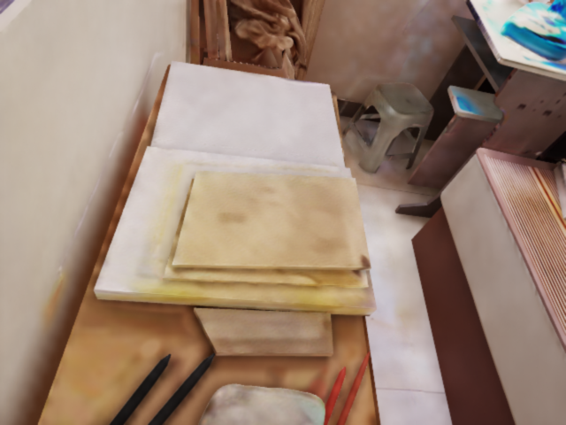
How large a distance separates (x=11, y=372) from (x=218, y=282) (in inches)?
7.24

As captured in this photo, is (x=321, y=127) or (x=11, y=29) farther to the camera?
(x=321, y=127)

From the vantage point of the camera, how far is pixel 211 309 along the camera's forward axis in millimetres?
362

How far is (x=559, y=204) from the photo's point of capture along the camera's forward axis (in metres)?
0.982

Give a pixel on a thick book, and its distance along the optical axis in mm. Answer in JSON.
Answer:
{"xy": [164, 181], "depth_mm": 429}

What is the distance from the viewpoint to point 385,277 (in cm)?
127.6

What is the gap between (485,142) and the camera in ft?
3.858

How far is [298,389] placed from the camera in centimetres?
34.4

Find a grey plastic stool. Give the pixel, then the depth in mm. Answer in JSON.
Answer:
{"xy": [392, 110], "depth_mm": 1414}

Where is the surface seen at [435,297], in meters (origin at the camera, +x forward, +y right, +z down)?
(1.191, 0.501, 0.277)

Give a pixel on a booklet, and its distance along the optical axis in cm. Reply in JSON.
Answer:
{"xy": [303, 228], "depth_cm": 41.8}

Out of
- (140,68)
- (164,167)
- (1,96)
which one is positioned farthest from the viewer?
(140,68)

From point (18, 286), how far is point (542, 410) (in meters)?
0.941

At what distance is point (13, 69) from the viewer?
24.7cm

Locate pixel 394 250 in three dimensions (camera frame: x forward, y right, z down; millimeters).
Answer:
(1359, 419, 141)

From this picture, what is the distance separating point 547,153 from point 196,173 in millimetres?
1255

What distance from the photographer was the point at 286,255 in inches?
15.41

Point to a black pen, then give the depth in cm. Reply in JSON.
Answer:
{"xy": [180, 393], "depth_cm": 31.2}

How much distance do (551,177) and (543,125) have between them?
0.184 metres

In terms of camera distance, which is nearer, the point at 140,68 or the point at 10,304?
the point at 10,304

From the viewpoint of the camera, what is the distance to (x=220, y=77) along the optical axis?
0.601 metres
